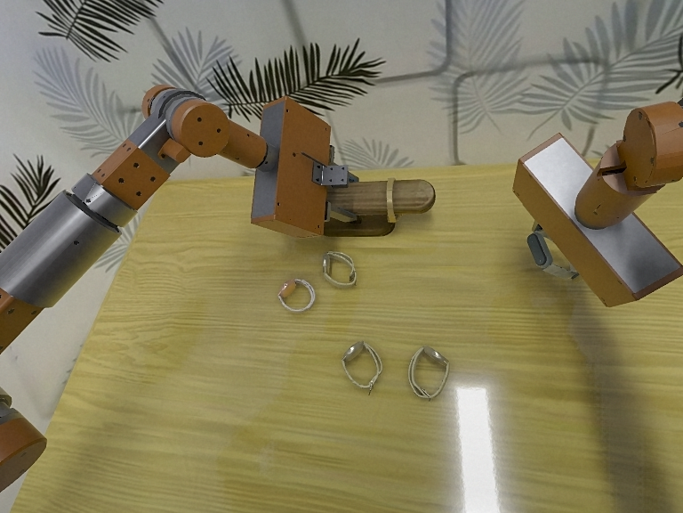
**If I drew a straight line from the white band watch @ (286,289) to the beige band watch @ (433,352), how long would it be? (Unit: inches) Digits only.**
9.2

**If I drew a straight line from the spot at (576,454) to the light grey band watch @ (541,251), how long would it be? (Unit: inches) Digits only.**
8.9

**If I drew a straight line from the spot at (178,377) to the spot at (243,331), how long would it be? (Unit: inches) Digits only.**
4.5

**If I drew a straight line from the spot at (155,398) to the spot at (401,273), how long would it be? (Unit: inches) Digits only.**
15.9

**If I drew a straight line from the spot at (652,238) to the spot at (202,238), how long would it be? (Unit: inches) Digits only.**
25.6

